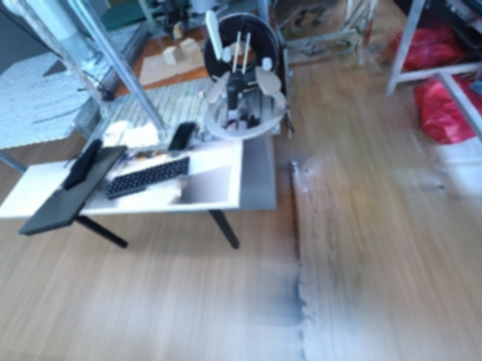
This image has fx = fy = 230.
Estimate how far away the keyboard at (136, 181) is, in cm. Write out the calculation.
Real size ≈ 28.0 cm
Edge pixels: (108, 190), (188, 167)
Apparent size = √((188 − 108)² + (190 − 167)²) = 83 px
Distance from the camera = focal length × real size ÷ apparent size = 230 × 28.0 ÷ 83 = 77.6 cm
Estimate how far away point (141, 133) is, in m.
0.92
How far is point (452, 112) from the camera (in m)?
1.40
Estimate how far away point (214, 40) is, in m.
0.65
